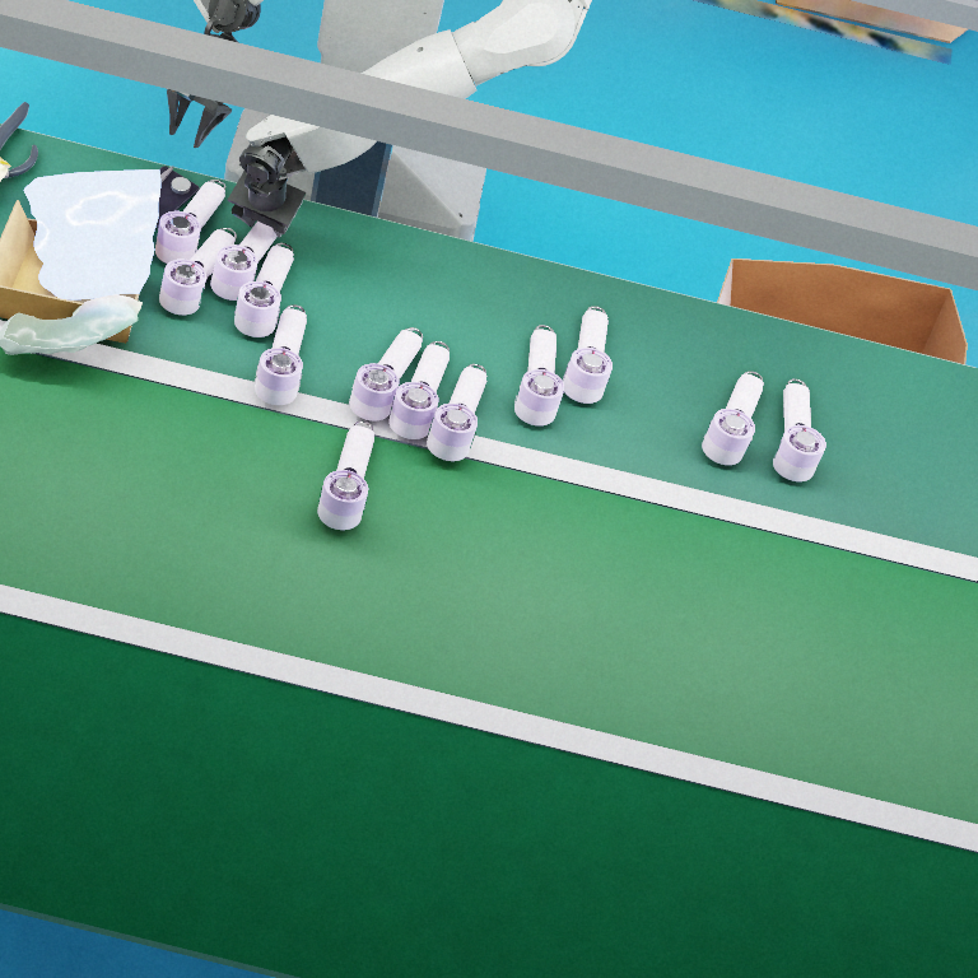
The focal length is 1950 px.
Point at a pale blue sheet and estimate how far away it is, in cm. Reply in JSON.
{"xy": [112, 240], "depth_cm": 298.8}
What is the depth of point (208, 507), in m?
2.773
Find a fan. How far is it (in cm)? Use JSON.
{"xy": [270, 280], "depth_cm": 298.8}
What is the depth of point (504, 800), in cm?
256.3
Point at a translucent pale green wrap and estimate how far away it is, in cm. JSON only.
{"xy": [103, 315], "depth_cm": 284.9}
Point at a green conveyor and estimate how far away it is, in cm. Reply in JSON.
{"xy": [73, 530], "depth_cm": 272.1}
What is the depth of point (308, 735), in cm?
258.2
